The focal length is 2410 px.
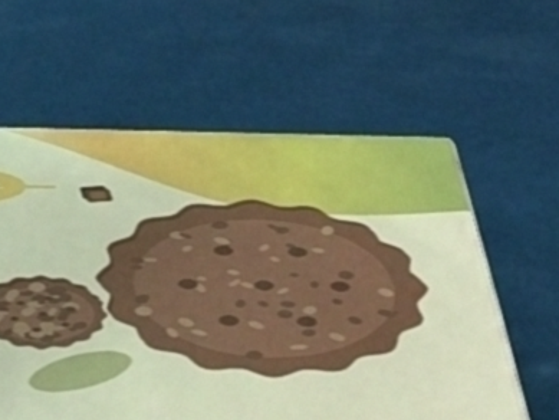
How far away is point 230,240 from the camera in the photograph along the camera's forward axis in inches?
13.76

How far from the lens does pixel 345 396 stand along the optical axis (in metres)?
0.32

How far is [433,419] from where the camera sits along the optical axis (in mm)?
312

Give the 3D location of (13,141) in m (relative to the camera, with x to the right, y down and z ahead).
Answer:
(-0.041, -0.011, 0.372)

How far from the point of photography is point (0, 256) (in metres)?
0.34

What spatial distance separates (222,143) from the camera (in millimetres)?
376

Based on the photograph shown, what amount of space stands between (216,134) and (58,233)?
4.0 centimetres

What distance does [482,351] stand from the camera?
327 millimetres

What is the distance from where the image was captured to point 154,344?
0.32 metres

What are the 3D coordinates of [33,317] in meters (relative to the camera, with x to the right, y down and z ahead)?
(-0.034, 0.015, 0.328)

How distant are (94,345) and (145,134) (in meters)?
0.06

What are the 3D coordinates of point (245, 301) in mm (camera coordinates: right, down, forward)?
(-5, 13, 335)

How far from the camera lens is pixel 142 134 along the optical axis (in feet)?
1.24

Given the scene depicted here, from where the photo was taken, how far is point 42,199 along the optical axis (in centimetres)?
35.7
